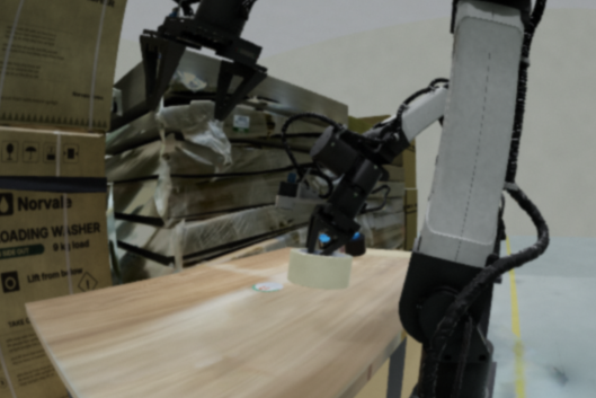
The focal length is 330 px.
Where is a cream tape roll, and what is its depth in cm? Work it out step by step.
Location: (310, 270)
Edge pixels: (288, 265), (350, 272)
Size in the image = √((350 - 288)² + (272 - 265)²) = 62 px
True size ≈ 9.6 cm
Depth = focal length × true size / size in the image = 330 × 9.6 / 62 = 51.1 cm
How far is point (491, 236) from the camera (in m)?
0.21
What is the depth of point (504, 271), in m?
0.17
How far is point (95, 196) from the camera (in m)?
1.03
